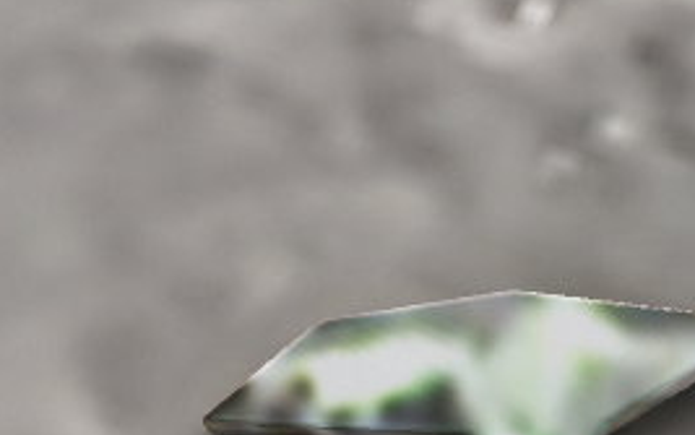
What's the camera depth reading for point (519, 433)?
Close to 13.1 cm.
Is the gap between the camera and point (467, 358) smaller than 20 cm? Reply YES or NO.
YES.
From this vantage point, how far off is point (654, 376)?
13.2 cm, roughly.
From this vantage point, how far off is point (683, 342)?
Depth: 13.3 cm.
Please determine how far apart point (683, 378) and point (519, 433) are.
They're about 2.2 cm apart.
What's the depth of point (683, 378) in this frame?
Somewhere near 13.2 cm.
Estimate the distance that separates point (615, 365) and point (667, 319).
Close to 0.9 cm.
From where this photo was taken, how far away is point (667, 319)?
Around 13.5 cm.
